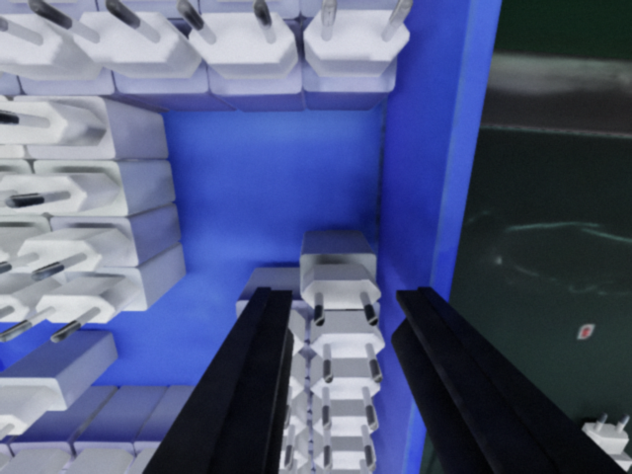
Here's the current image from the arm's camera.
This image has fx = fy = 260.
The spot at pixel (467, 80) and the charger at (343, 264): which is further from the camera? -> The charger at (343, 264).
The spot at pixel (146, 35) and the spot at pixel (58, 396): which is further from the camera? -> The spot at pixel (58, 396).
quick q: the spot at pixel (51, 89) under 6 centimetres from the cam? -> No.
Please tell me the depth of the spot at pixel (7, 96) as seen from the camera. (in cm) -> 10.6 centimetres.
